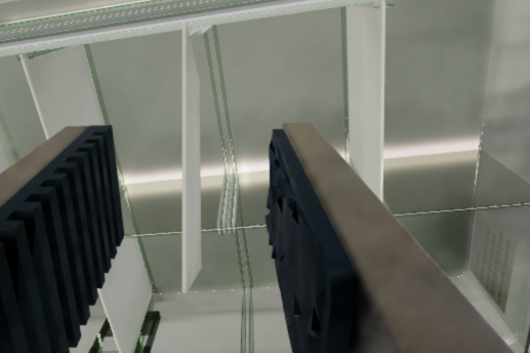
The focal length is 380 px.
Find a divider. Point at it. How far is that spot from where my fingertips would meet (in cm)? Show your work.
Where the fingertips would meet: at (190, 183), depth ≈ 7.6 cm
Divider: at (190, 272), depth ≈ 8.8 cm
Ahead = object depth - fingertip depth = 8.8 - 7.6 = 1.2 cm
Right of the fingertips ≈ -0.1 cm
Down from the fingertips ≈ 2.2 cm
Total distance = √(ahead² + right² + down²) = √(1.2² + (-0.1)² + 2.2²) = 2.5 cm
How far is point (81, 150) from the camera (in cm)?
6.1
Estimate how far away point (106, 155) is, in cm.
7.0
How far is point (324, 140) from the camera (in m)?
0.06
